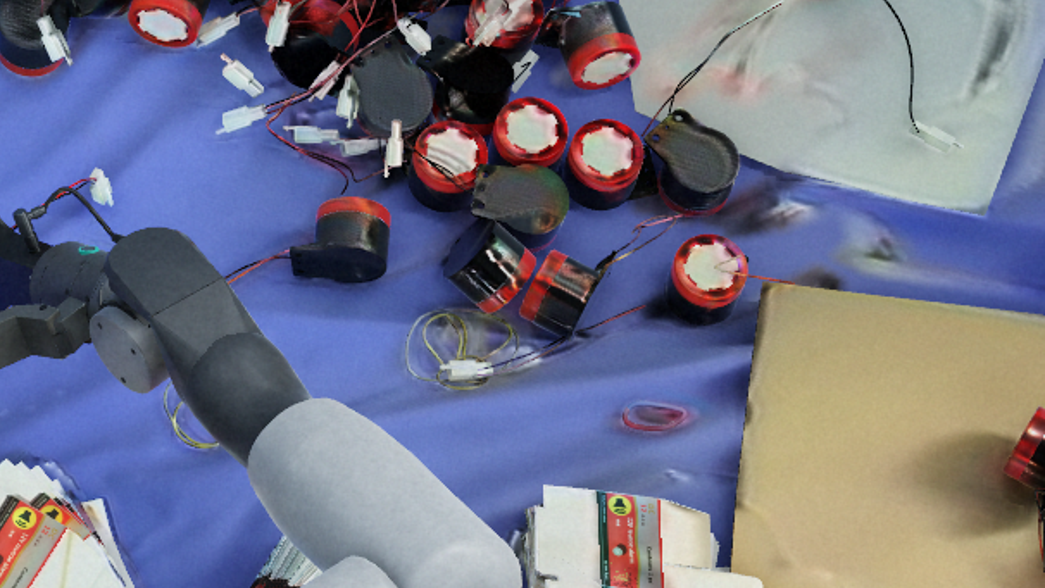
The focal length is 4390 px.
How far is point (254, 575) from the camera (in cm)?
300.7
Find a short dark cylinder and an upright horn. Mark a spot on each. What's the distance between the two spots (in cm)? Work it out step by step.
Short dark cylinder: pixel (523, 199), depth ≈ 309.0 cm
Upright horn: pixel (709, 288), depth ≈ 307.6 cm
Gap in the image plane ≈ 14.4 cm
Depth gap = 309.0 − 307.6 = 1.4 cm
Distance = √(gap in the image plane² + depth gap²) = √(14.4² + 1.4²) = 14.5 cm
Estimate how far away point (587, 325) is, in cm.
310.2
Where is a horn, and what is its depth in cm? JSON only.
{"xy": [550, 302], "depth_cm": 305.8}
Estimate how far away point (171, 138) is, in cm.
314.2
